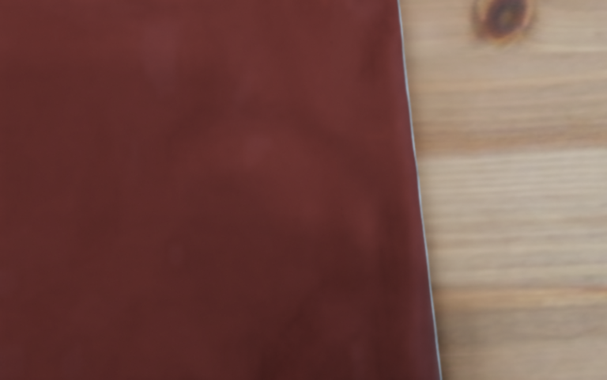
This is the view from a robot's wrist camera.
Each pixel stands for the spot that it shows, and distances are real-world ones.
- Distance (pixel (474, 206), pixel (272, 343)): 7.6 cm.
- Distance (pixel (495, 227), pixel (325, 53)): 7.7 cm.
- Distance (pixel (530, 152), pixel (243, 207)): 9.3 cm.
- sensor-to-pixel (243, 207) distance: 16.7 cm.
- camera-to-pixel (530, 152) distance: 17.5 cm.
- pixel (272, 343) z distance from camera: 16.2 cm.
- range to pixel (325, 53): 17.3 cm.
